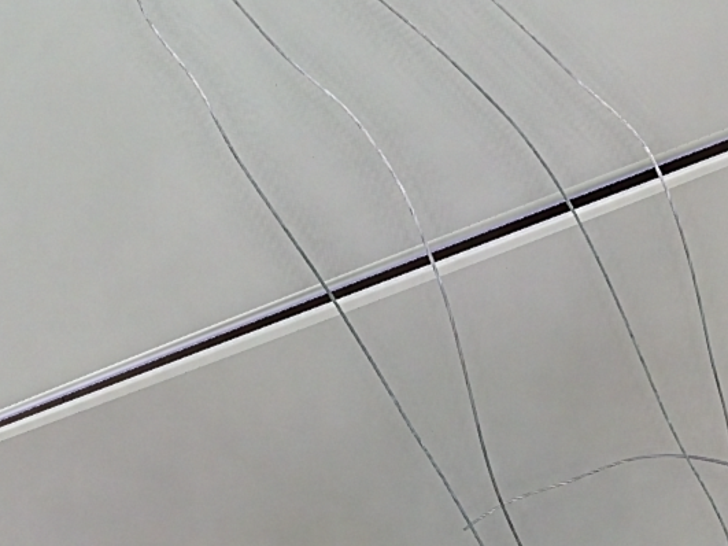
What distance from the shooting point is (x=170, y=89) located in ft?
0.47

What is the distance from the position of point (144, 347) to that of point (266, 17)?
7.7 cm

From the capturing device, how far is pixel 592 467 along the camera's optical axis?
133 mm

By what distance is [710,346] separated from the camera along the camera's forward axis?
0.431 ft

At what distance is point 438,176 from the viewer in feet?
0.46

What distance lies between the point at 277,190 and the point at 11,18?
82mm

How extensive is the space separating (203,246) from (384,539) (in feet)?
0.24

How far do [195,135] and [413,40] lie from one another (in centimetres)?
5.1

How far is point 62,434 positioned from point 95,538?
25 millimetres

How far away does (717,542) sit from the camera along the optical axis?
132 millimetres

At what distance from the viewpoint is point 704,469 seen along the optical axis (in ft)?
0.43

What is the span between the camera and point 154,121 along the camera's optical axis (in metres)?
0.14

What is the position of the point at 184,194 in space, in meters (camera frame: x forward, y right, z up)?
(0.143, -0.039, 0.017)

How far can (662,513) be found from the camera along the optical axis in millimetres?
132

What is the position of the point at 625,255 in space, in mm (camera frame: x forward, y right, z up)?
(132, 53, 4)

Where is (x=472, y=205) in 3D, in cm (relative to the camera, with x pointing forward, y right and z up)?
(14.0, 2.2, 1.4)

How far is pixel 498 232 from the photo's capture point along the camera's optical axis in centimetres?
86.2
